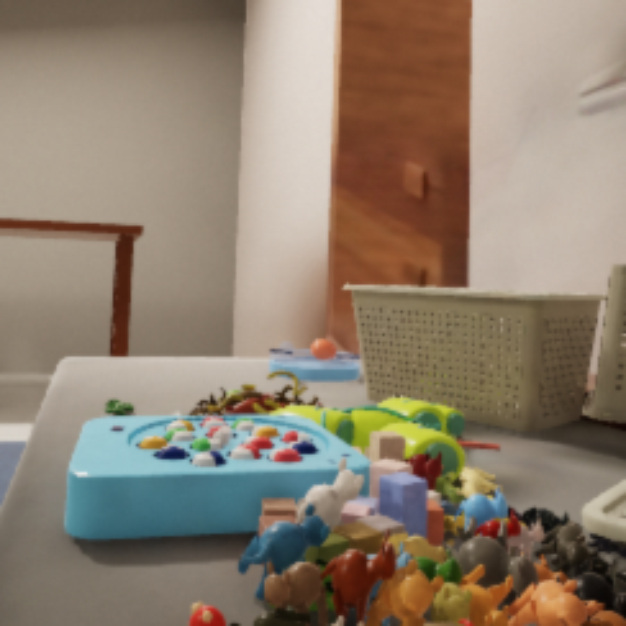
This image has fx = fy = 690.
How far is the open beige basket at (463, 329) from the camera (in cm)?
76.5
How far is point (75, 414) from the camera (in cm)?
70.2
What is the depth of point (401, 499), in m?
0.37
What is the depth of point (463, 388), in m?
0.75
